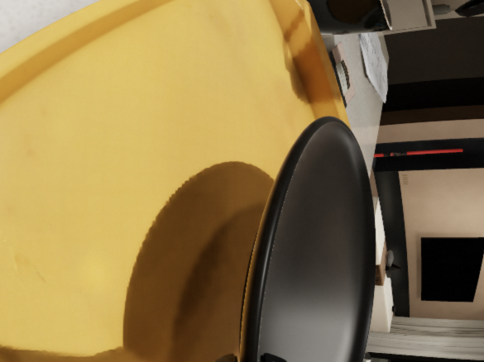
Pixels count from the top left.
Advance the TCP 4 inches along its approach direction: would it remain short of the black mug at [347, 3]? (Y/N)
Y
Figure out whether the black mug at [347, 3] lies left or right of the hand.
right
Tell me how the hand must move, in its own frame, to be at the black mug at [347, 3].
right 3.8 inches; up 10.5 inches; forward 7.1 inches
